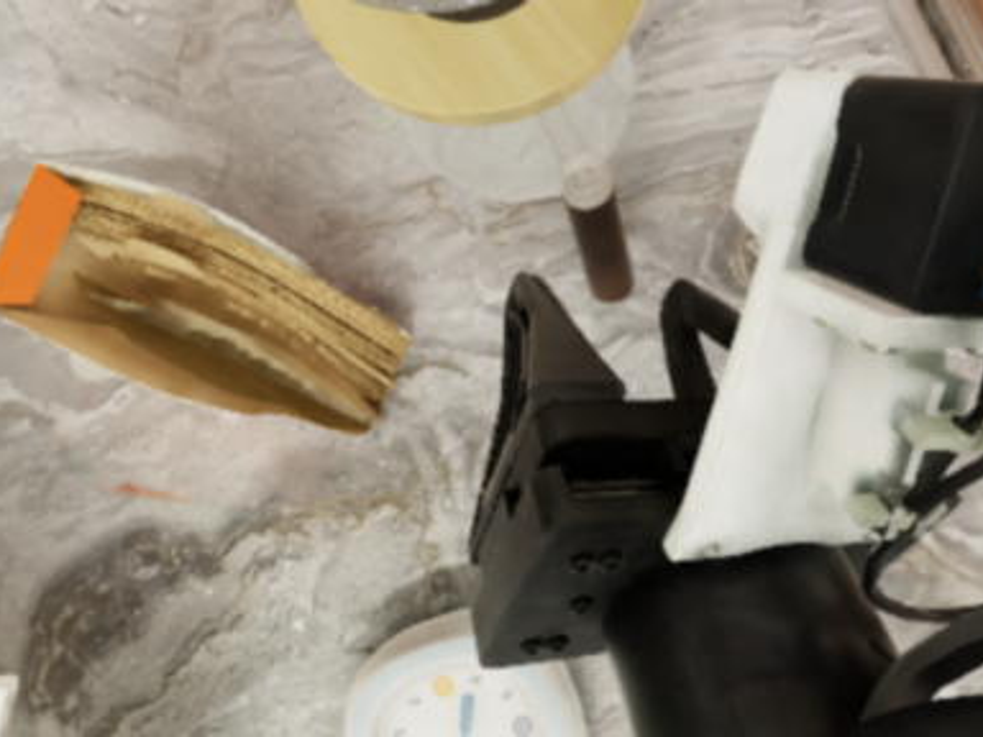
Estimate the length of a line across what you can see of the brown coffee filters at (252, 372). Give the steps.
Actual size ≈ 12.6 cm
Edge pixels: (79, 286), (365, 429)
Apparent size = √((365 - 79)² + (429 - 286)²) = 320 px
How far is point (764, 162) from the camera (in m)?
0.130
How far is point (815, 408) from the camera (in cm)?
13.5
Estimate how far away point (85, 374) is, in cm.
36.6
